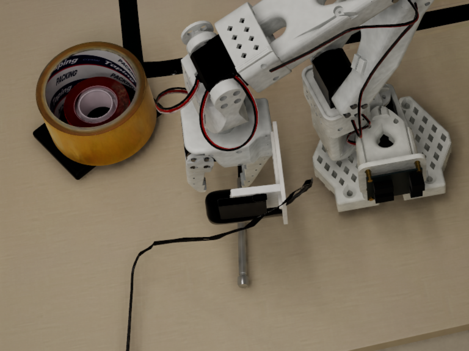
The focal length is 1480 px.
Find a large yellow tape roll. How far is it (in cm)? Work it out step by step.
Location: (102, 146)
Endpoints: (73, 46), (120, 161)
Span in the image = sqrt((120 - 73)^2 + (161 - 46)^2) = 124 px
Physical span ≈ 10.3 cm
Depth = focal length * physical span / span in the image = 1480 * 10.3 / 124 = 122.9 cm
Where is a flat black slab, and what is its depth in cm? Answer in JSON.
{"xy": [44, 134], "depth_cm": 124.1}
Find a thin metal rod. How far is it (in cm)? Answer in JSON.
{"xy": [241, 255], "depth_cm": 116.7}
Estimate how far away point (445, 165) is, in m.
1.178
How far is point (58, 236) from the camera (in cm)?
120.1
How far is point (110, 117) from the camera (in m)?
1.210
